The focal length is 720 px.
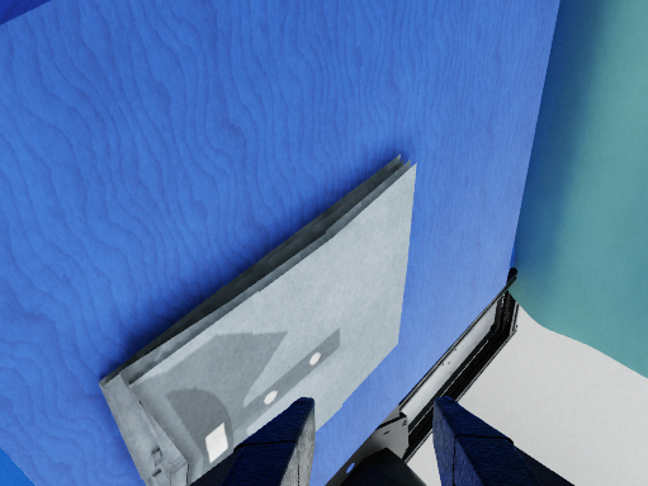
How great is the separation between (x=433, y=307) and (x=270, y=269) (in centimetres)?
26.8

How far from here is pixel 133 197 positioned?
282 millimetres

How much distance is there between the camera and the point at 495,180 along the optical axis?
0.568 metres

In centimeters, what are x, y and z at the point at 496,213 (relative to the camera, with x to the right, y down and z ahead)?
(14.7, -2.5, 60.8)

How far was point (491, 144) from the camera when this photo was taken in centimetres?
52.5

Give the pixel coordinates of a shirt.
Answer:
[169,419]

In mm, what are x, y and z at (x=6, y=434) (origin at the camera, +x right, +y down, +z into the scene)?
(-127, 77, 295)

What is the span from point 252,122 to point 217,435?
0.170m

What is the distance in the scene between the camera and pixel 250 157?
1.060 ft

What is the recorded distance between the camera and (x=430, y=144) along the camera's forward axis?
0.450m

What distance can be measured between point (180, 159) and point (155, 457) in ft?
0.528

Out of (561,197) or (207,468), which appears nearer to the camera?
(207,468)

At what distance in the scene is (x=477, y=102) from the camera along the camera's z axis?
47.2 cm

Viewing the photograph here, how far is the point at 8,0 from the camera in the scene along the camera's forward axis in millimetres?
217

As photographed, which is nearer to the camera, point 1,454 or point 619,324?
point 1,454

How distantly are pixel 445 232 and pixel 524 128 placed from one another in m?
0.107

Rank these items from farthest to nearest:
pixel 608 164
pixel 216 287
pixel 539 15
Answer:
1. pixel 608 164
2. pixel 539 15
3. pixel 216 287

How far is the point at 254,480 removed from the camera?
128mm
